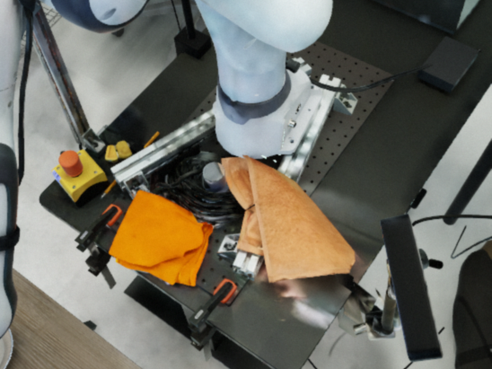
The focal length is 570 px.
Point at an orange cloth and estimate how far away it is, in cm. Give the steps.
Pixel: (162, 253)
Edge pixels: (121, 223), (204, 254)
Span in the image = sqrt((204 - 121)^2 + (254 - 223)^2) = 89 px
True span ≈ 16.5 cm
Distance from the camera = focal length * true span / span in the image = 570 * 16.5 / 89 = 105.7 cm
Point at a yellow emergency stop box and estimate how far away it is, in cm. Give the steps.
Pixel: (76, 180)
Edge pixels: (62, 188), (95, 162)
Span in the image = sqrt((95 - 62)^2 + (188 - 162)^2) = 42 px
True span ≈ 7.9 cm
Distance from the camera = focal length * true span / span in the image = 570 * 7.9 / 42 = 107.2 cm
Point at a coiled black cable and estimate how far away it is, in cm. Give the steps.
Pixel: (194, 185)
Edge pixels: (185, 158), (209, 223)
Span in the image = sqrt((209 - 185)^2 + (223 - 158)^2) = 69 px
True span ≈ 13.1 cm
Distance from the camera = focal length * true span / span in the image = 570 * 13.1 / 69 = 108.2 cm
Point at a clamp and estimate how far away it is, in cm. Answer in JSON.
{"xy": [84, 238], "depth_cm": 102.0}
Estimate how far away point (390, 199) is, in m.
1.057
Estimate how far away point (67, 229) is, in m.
1.898
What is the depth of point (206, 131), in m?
1.105
